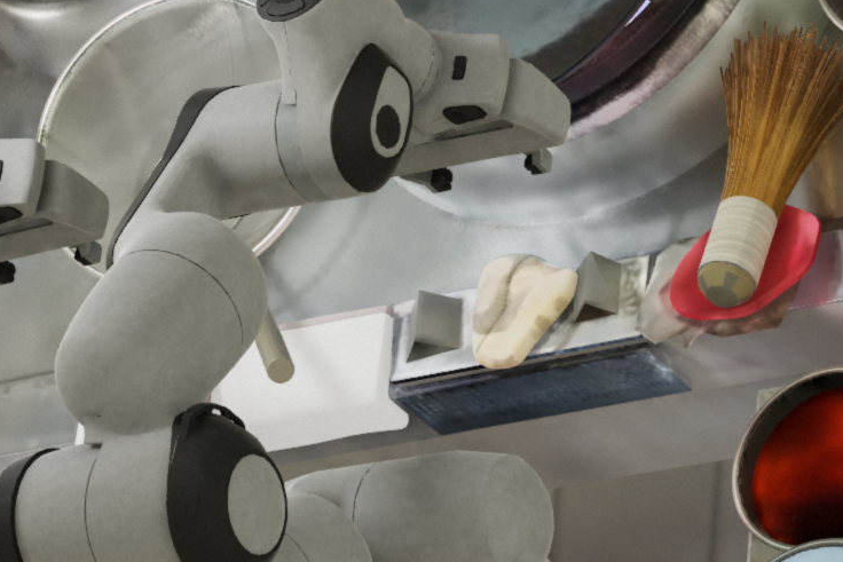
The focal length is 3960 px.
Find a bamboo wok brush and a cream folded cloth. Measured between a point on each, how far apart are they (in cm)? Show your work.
Bamboo wok brush: pixel (779, 84), depth ≈ 330.7 cm
Cream folded cloth: pixel (506, 333), depth ≈ 334.1 cm
Gap in the image plane ≈ 30.9 cm
Depth gap = 334.1 - 330.7 = 3.4 cm
Straight-line distance = sqrt(gap in the image plane^2 + depth gap^2) = sqrt(30.9^2 + 3.4^2) = 31.1 cm
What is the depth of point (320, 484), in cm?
294.0
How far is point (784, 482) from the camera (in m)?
3.096
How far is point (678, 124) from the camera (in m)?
3.404
